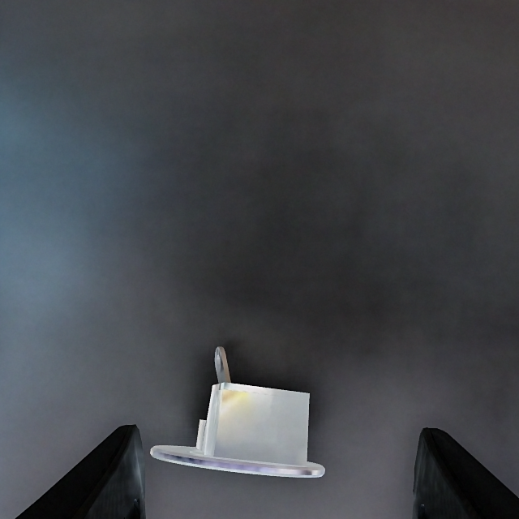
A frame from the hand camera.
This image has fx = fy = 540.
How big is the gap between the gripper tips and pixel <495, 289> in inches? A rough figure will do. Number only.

2

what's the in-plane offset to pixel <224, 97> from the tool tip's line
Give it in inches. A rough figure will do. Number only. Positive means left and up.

0, 2

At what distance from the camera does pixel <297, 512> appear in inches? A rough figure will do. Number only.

5

